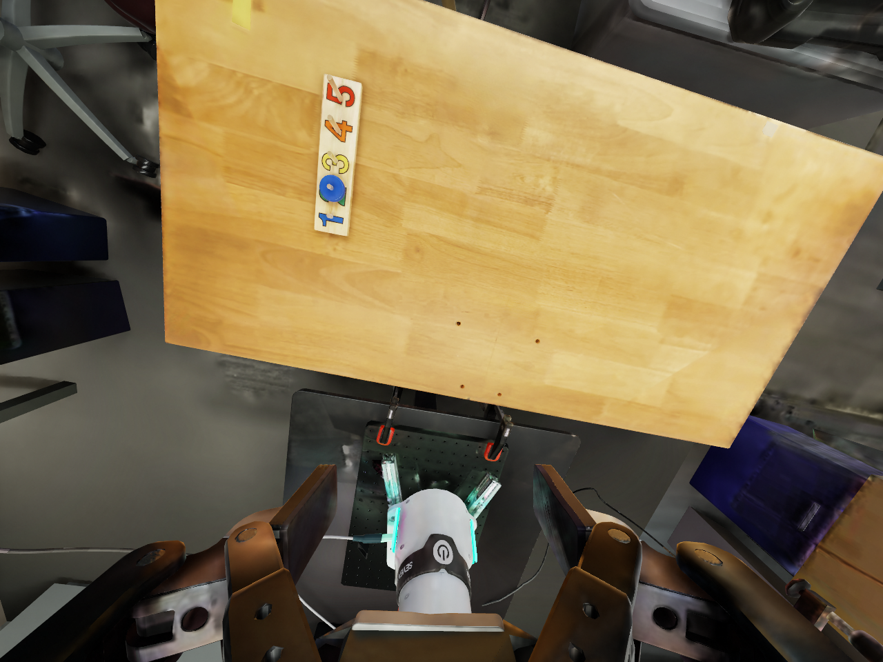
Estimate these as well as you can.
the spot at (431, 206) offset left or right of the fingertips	left 14 millimeters
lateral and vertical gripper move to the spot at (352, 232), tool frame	left 149 millimeters / up 223 millimeters
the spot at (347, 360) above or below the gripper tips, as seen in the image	above
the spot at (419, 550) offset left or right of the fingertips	left 33 millimeters
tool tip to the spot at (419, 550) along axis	306 millimeters
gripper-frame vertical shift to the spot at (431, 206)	up 264 millimeters
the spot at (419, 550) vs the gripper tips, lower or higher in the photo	lower
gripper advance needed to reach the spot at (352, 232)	342 millimeters
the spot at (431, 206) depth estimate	460 millimeters
